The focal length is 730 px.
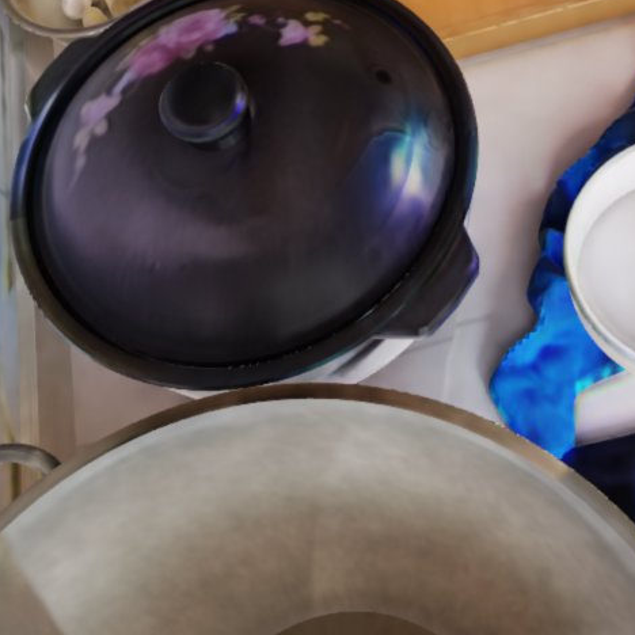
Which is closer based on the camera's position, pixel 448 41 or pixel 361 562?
pixel 361 562

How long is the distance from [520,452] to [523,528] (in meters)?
0.050

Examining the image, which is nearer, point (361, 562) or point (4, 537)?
point (4, 537)

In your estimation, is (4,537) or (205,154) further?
(205,154)

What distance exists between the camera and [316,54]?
1.430 ft

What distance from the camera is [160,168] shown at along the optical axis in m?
0.427

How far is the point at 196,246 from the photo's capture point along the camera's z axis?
16.10 inches

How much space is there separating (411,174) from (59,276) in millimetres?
211

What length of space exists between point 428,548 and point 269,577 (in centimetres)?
8.6

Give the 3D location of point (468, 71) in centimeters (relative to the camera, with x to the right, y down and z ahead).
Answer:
(12.1, -18.8, 57.7)

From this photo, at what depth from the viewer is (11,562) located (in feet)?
1.086

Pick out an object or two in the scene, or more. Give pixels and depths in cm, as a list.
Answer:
- black floral pot lid (197, 224): 41.1 cm

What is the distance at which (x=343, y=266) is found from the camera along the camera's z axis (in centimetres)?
39.8

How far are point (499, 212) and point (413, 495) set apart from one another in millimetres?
260

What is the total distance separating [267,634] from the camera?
0.385 metres

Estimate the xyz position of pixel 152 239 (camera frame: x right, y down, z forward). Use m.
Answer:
(-0.083, -0.039, 0.418)

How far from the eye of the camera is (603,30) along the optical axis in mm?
558

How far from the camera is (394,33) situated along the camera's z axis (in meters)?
0.463
